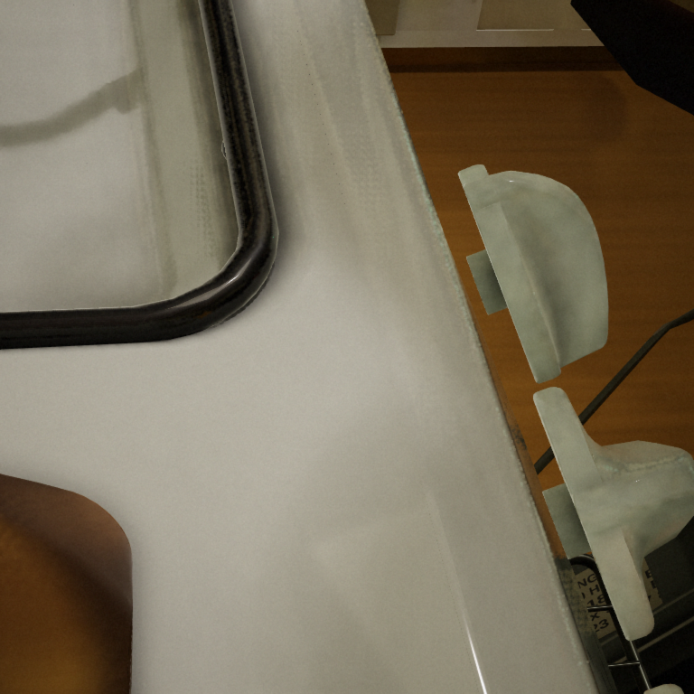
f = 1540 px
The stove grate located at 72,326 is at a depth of 23.6 centimeters.
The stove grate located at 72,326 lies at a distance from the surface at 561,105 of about 181.6 centimeters.
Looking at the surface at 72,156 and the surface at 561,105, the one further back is the surface at 561,105.
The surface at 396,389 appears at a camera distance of 23.3 centimeters.
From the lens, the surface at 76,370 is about 23.0 centimeters away.
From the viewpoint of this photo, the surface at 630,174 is 190.0 centimeters away.
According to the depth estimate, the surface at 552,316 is 34.3 centimeters from the camera.
